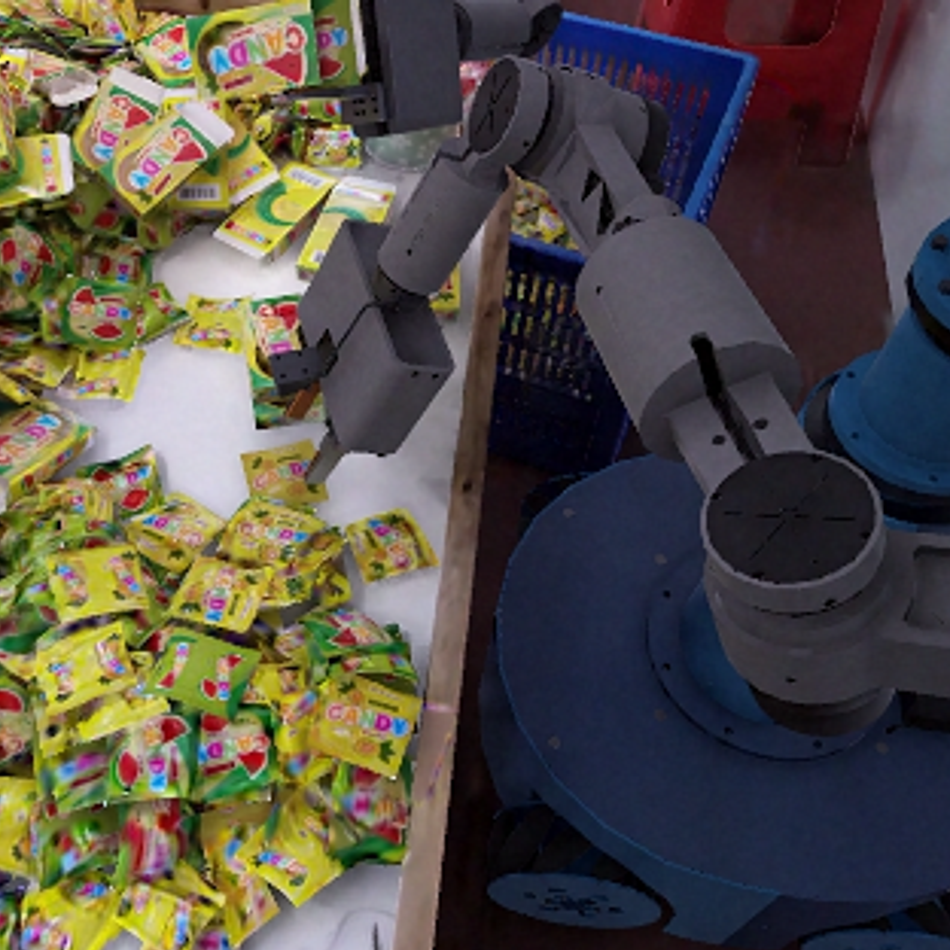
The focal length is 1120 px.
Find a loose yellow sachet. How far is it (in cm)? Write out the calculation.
Position in the image: (379, 546)
Endpoints: (356, 557), (423, 534)
Apparent size = √((423 − 356)² + (557 − 534)²) = 71 px
Real size ≈ 5.2 cm
Distance from the camera = focal length × real size / apparent size = 1120 × 5.2 / 71 = 82.0 cm
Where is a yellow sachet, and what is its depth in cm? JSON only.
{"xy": [284, 470], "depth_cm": 86.5}
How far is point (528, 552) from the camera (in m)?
1.27
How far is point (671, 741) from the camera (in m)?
1.14
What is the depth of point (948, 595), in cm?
44.3
